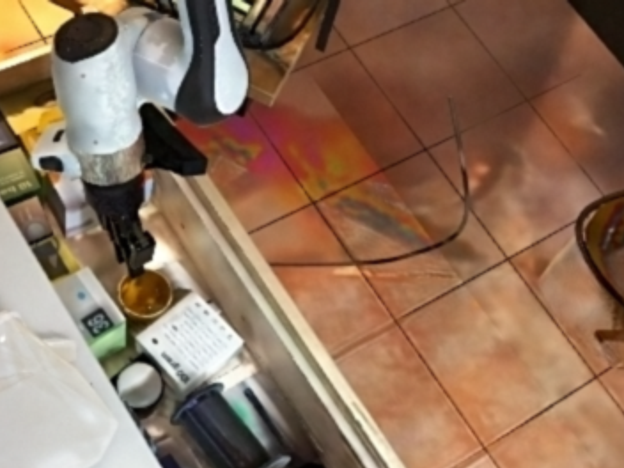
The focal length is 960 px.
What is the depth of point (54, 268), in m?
1.245
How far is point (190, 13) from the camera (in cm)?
98.2
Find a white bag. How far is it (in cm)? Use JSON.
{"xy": [23, 435], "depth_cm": 97.5}
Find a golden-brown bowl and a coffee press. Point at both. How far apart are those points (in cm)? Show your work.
Golden-brown bowl: at (137, 288), depth ≈ 130.3 cm
Coffee press: at (243, 447), depth ≈ 118.5 cm
Difference across the image ≈ 25.2 cm
Depth difference = 130.3 − 118.5 = 11.8 cm
Distance = √(difference across the image² + depth difference²) = √(25.2² + 11.8²) = 27.8 cm
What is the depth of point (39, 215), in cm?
127.3
